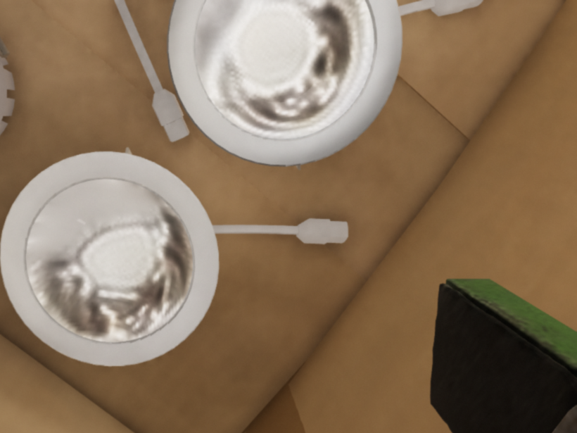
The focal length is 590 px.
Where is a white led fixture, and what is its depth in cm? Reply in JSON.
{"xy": [177, 127], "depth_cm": 21.5}
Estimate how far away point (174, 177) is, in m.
0.17
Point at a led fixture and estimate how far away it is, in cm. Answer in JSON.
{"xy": [100, 277], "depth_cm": 19.6}
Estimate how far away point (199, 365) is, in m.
0.24
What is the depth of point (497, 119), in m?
0.21
